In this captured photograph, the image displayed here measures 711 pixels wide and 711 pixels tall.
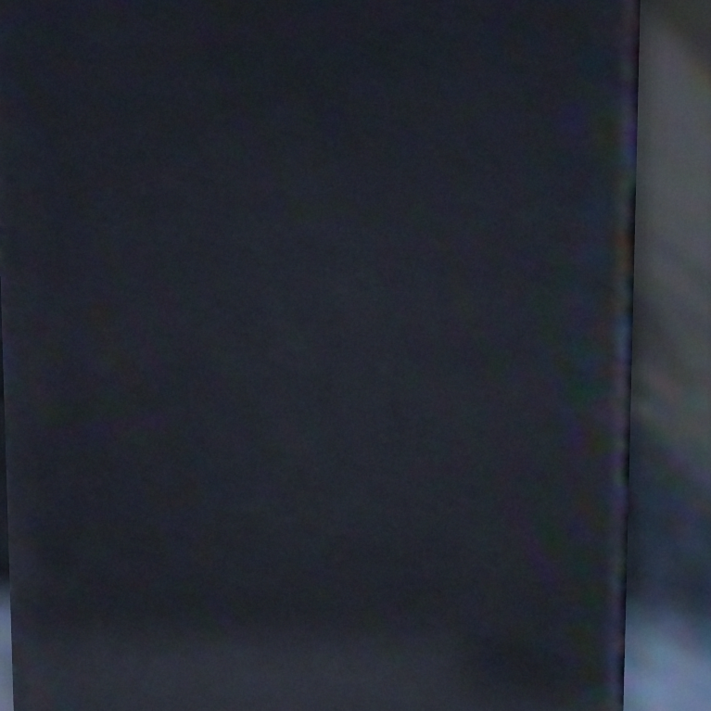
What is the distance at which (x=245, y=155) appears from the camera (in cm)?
6.9

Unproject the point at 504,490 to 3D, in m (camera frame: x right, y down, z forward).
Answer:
(0.016, 0.014, 0.073)

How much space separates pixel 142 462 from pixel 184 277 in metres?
0.020

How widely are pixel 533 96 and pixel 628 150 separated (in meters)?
0.011

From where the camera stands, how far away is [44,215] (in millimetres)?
70

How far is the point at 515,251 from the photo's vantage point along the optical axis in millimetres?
70

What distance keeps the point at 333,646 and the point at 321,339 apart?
0.034 m

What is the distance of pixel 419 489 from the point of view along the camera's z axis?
0.073 meters

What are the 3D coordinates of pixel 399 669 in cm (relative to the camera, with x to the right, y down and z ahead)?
(0.5, 3.5, 7.6)

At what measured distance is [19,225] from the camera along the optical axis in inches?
2.75

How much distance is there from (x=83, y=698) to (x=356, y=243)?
58 millimetres

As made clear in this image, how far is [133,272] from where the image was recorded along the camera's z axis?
70mm

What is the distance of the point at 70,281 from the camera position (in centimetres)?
7.1

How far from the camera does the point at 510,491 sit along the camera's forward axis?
0.073 m

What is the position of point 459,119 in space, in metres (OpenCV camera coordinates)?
(0.010, -0.023, 0.068)

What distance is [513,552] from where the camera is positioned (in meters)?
0.074

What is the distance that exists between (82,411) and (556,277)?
51mm

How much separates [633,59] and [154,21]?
0.046 meters
